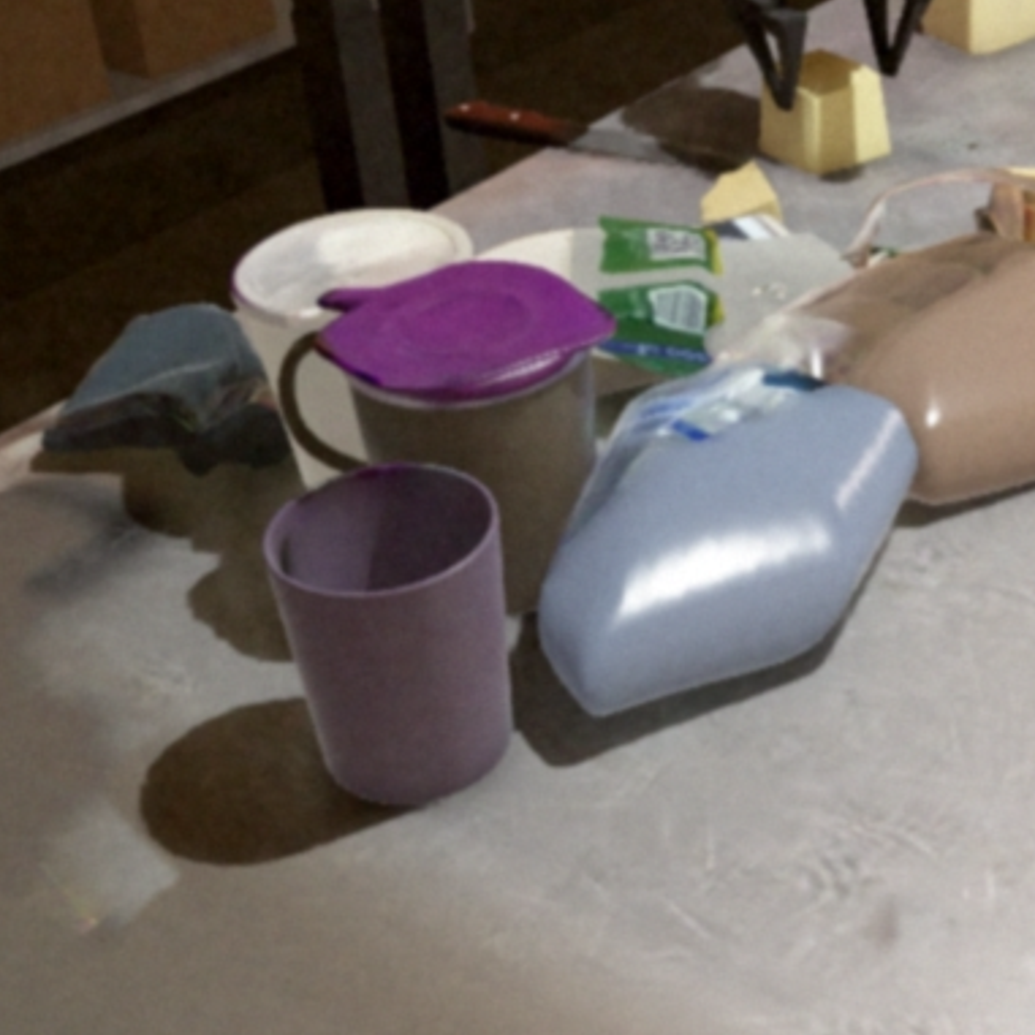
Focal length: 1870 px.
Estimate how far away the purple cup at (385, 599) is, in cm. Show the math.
True size ≈ 13.7 cm
Edges: (376, 467), (399, 803)
Size in pixels = √((399 − 376)² + (803 − 467)²) = 337 px
Distance from the camera = focal length × true size ÷ size in pixels = 1870 × 13.7 ÷ 337 = 76.0 cm
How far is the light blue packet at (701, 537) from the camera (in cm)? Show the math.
True size ≈ 12.7 cm
Edges: (587, 480), (842, 608)
Size in pixels = √((842 − 587)² + (608 − 480)²) = 285 px
Distance from the camera = focal length × true size ÷ size in pixels = 1870 × 12.7 ÷ 285 = 83.3 cm
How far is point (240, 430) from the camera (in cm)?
96.8
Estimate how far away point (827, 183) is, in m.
1.245
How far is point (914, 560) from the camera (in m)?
0.868
